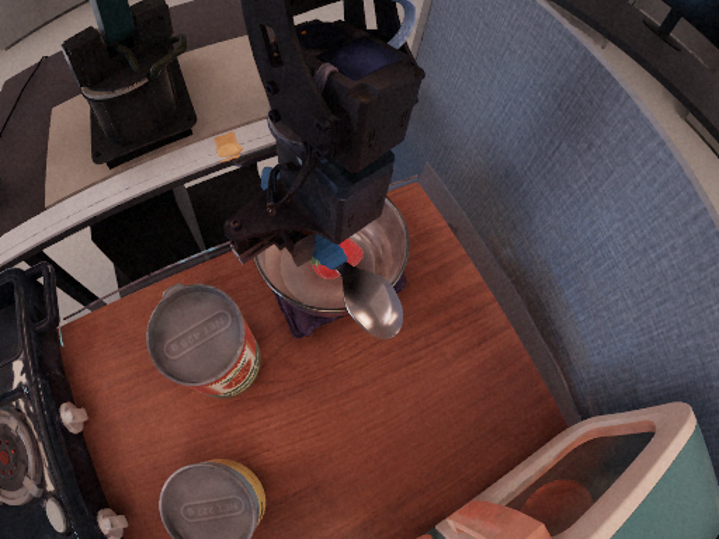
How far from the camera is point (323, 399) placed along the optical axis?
28.2 centimetres

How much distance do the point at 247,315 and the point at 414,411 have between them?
0.526ft

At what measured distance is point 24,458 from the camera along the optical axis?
18.0 centimetres

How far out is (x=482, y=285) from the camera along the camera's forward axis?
34.2cm

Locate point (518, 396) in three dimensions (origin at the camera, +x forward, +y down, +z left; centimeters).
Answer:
(30.0, 11.4, -14.3)

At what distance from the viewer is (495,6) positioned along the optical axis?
0.31 m

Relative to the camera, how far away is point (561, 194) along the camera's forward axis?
0.31 m

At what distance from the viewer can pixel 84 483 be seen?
0.647ft

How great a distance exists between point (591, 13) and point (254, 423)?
4.191 ft

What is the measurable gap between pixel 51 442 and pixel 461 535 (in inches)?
12.16

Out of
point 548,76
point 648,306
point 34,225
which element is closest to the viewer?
point 648,306

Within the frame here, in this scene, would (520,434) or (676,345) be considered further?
(520,434)

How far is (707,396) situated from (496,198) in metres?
0.31

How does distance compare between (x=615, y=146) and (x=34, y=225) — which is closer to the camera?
(x=615, y=146)

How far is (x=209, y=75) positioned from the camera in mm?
424

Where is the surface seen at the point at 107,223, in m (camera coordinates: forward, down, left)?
(0.535, -0.078, 0.433)

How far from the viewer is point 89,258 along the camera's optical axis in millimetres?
1026
